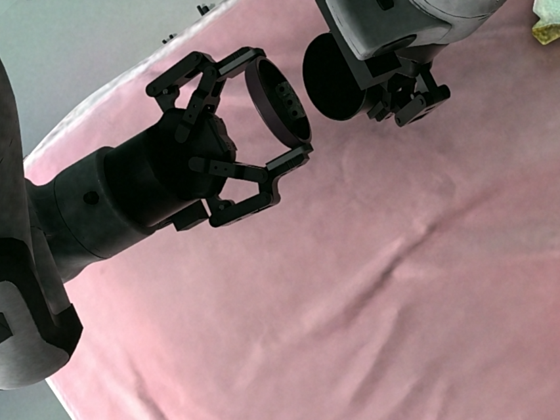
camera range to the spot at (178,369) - 1.114 m
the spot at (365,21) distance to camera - 0.733 m
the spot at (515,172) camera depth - 1.033 m
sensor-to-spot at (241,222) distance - 1.100 m
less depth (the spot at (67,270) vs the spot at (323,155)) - the spot at (67,270)
